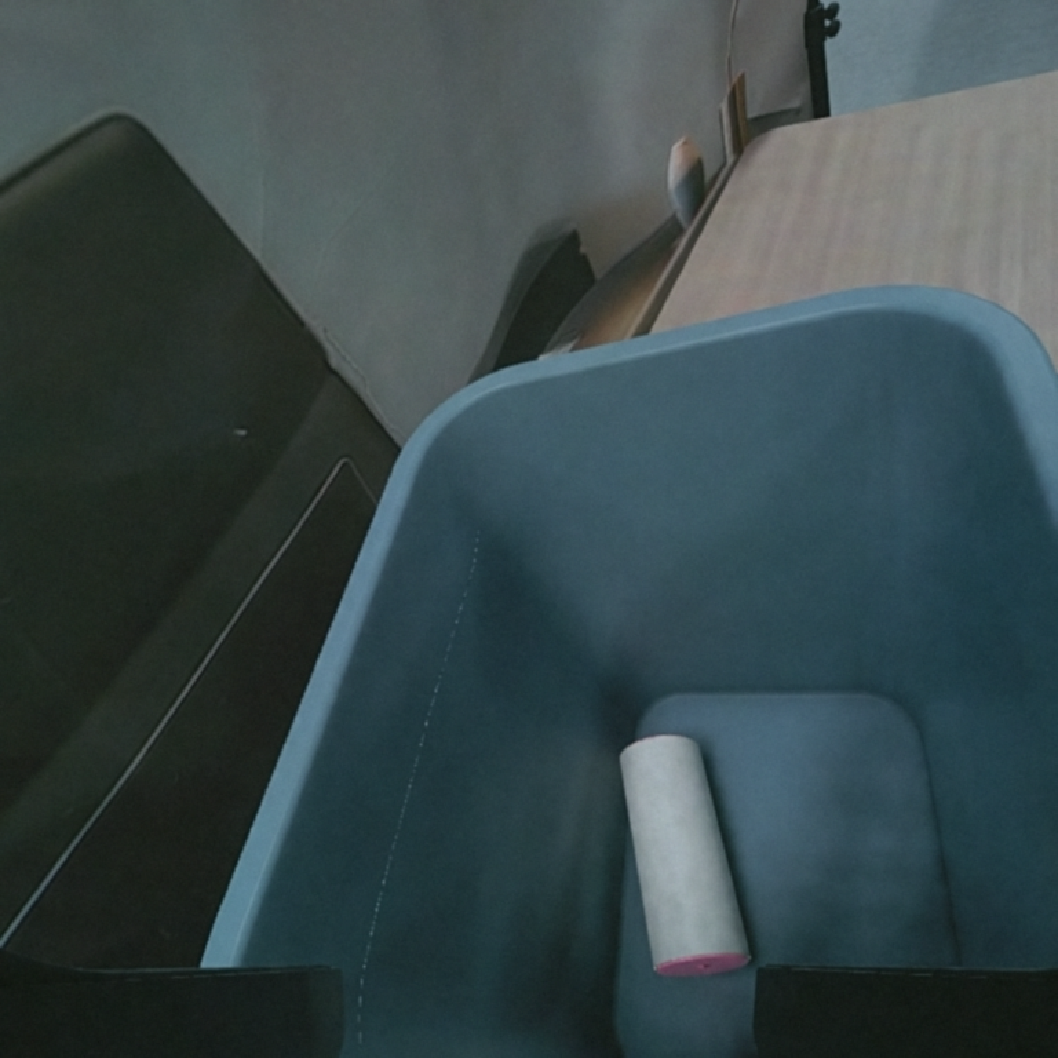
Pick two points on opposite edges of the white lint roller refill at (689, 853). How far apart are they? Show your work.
Actual size ≈ 4.2 cm
Endpoints: (638, 866), (723, 845)
Apparent size = √((723 − 638)² + (866 − 845)²) = 88 px
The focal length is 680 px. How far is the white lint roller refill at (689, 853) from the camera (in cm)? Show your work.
Distance = focal length × actual size / apparent size = 680 × 4.2 / 88 = 32.5 cm
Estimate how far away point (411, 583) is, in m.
0.234
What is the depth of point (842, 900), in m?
0.316
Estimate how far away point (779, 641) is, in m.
0.348
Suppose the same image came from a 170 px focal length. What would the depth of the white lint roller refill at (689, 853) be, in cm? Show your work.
Distance = focal length × actual size / apparent size = 170 × 4.2 / 88 = 8.1 cm
